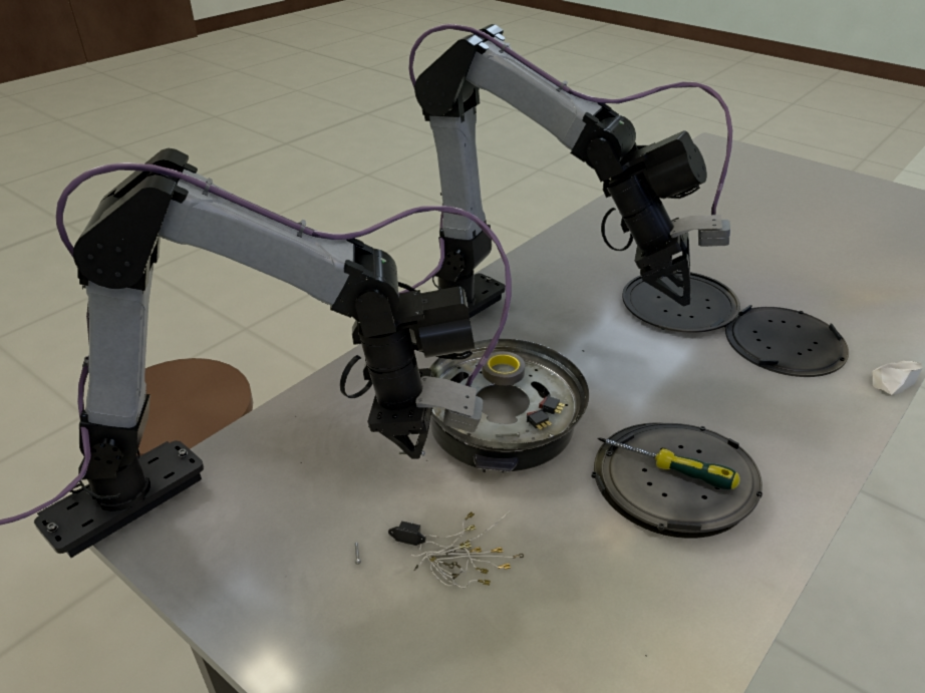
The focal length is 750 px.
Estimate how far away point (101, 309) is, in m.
0.762
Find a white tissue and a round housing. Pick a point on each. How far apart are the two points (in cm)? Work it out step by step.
White tissue: at (895, 379), depth ≈ 118.4 cm
Round housing: at (476, 454), depth ≈ 103.0 cm
Difference across the image ≈ 67.3 cm
Depth difference = 118.4 - 103.0 = 15.4 cm
Total distance = √(difference across the image² + depth difference²) = √(67.3² + 15.4²) = 69.0 cm
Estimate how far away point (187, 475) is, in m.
0.983
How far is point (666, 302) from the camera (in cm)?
138.8
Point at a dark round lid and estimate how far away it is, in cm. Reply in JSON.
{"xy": [809, 352], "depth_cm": 127.0}
